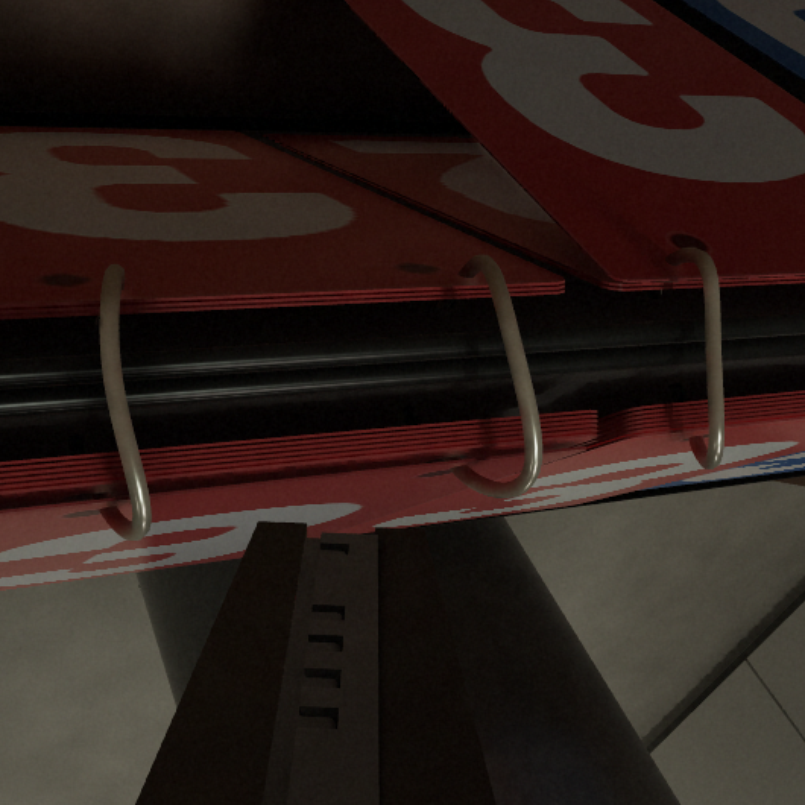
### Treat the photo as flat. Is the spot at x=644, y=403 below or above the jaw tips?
The spot at x=644, y=403 appears above the jaw tips in the photo.

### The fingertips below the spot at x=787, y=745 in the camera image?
No.

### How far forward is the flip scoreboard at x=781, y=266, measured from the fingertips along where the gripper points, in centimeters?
The flip scoreboard at x=781, y=266: 8.5 centimeters.

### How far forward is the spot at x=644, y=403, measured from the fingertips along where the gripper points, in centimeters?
The spot at x=644, y=403: 9.6 centimeters.

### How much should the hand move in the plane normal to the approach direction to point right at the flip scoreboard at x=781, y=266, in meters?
In the end effector's frame, pointing the fingers straight at the flip scoreboard at x=781, y=266 calls for a shift of 0.060 meters to the right and 0.013 meters up.

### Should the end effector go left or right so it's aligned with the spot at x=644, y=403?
The spot at x=644, y=403? right.

